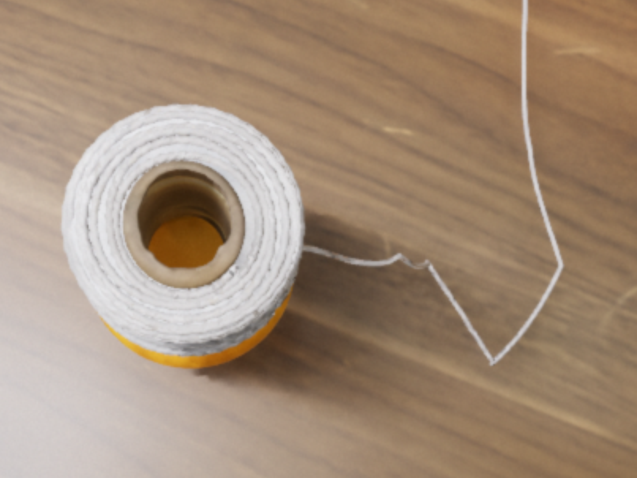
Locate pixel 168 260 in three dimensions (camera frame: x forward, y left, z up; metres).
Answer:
(0.406, 0.045, -0.006)

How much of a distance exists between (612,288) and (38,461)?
0.179 metres

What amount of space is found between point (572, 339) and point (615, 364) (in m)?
0.014

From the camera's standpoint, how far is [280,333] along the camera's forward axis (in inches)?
16.04

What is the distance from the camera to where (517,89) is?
0.425 m

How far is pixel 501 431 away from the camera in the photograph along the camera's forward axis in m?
0.408

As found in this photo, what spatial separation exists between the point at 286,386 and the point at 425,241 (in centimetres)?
6.1

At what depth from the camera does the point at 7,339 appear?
400 millimetres

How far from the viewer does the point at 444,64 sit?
425mm

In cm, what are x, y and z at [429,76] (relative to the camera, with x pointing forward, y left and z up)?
(42.3, -3.3, 4.9)

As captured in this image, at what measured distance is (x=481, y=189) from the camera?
419 mm

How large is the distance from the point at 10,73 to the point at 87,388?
100 mm

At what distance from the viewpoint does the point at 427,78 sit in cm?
42.3

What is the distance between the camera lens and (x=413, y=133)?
42.0 centimetres

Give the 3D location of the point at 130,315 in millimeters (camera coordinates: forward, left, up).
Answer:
(268, 37, -15)

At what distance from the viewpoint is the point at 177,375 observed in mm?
403
